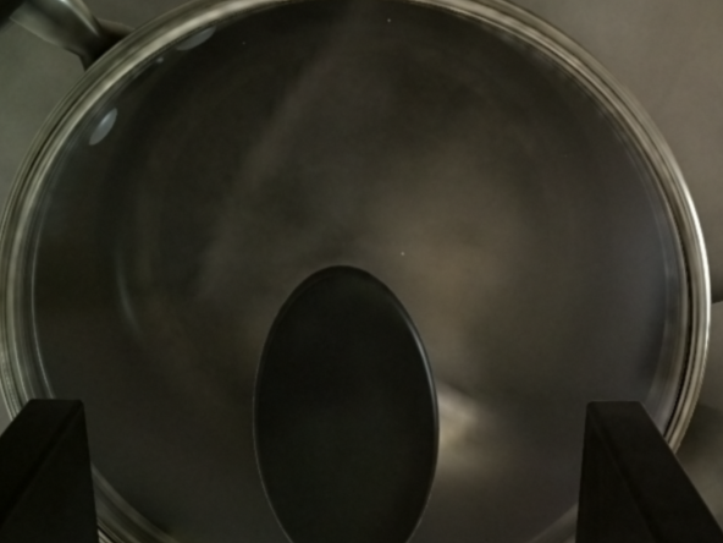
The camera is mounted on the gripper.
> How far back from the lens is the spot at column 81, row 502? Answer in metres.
about 0.111 metres
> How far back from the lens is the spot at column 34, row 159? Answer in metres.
about 0.203 metres
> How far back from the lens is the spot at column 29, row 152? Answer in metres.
about 0.202 metres
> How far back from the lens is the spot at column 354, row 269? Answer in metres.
about 0.165 metres
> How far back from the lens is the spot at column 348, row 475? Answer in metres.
about 0.174 metres
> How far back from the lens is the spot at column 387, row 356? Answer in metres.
about 0.167 metres
